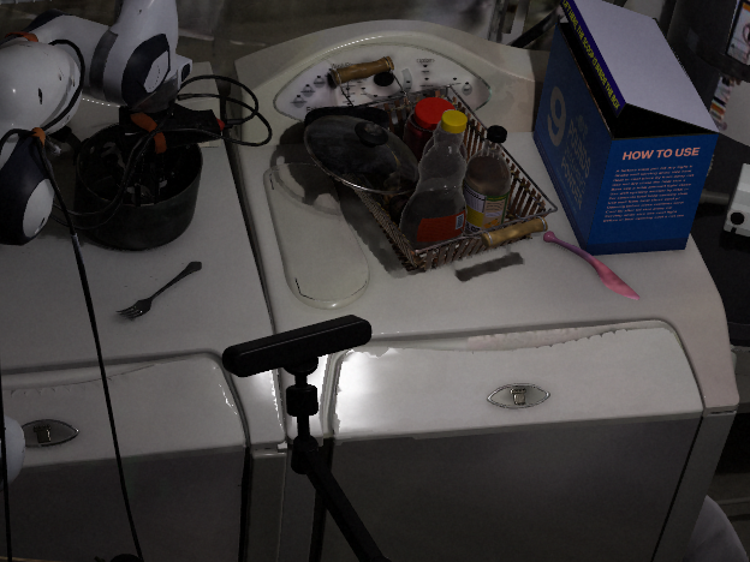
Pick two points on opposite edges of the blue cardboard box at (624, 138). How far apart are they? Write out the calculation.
Real size ≈ 38.1 cm
Opposite edges: (602, 254), (649, 16)
Size in the image = √((649 − 602)² + (254 − 16)²) = 243 px
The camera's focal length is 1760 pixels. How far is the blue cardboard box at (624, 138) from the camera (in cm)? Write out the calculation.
Distance from the camera = focal length × real size / size in the image = 1760 × 38.1 / 243 = 276.0 cm
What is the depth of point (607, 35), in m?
2.640
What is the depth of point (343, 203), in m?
2.752
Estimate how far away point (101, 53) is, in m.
2.223
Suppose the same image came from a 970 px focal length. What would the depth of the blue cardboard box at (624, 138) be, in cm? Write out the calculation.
Distance from the camera = focal length × real size / size in the image = 970 × 38.1 / 243 = 152.1 cm
